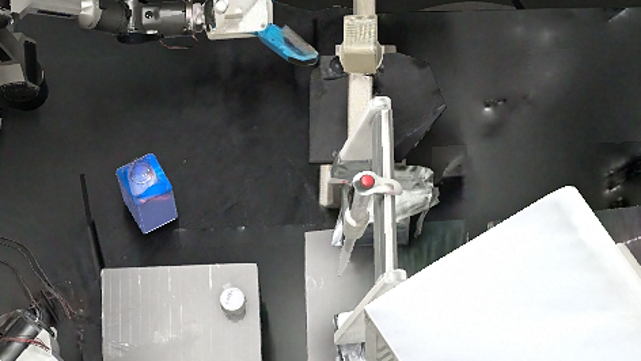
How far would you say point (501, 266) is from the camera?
10.789 feet

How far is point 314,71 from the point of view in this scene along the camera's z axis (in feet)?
12.781

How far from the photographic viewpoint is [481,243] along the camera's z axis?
3.301 m

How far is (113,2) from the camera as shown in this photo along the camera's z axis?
12.552 ft

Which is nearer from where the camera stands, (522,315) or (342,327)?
(522,315)

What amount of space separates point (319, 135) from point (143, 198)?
303mm

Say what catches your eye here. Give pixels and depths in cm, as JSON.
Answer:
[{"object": "white pipette", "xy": [364, 181], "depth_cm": 342.3}, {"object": "blue bottle", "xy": [135, 186], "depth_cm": 385.9}]

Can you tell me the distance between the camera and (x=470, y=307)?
10.728 ft

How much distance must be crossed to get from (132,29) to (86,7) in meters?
0.090

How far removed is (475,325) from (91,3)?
3.013 ft

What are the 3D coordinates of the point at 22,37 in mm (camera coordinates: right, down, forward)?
(-494, -237, 3973)

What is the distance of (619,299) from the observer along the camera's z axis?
3266mm

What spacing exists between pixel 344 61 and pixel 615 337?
66.8 centimetres

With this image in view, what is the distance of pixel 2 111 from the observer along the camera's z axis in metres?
4.101

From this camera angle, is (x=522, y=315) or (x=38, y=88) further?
(x=38, y=88)

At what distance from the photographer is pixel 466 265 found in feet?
10.797

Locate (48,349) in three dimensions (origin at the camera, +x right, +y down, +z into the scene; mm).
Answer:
(-394, 245, 3460)
